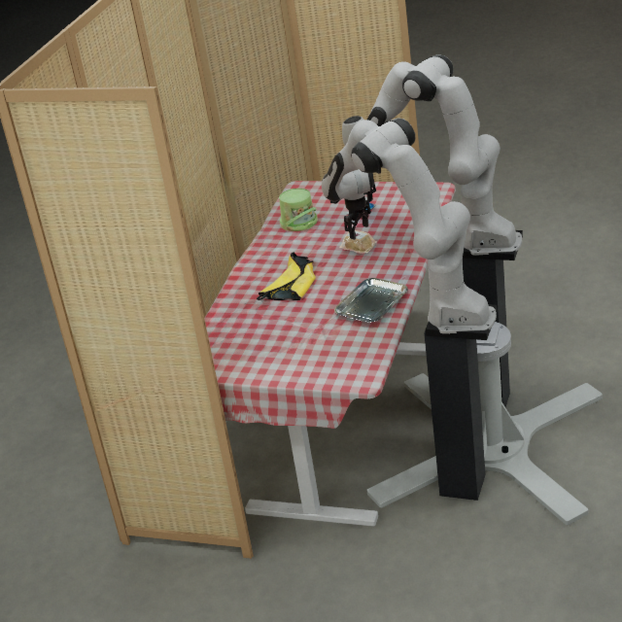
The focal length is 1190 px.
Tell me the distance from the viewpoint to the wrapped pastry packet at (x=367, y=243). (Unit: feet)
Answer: 14 ft
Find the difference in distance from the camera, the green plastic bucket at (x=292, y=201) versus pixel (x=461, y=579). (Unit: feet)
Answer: 2 ft
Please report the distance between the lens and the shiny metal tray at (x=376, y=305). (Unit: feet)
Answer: 13 ft
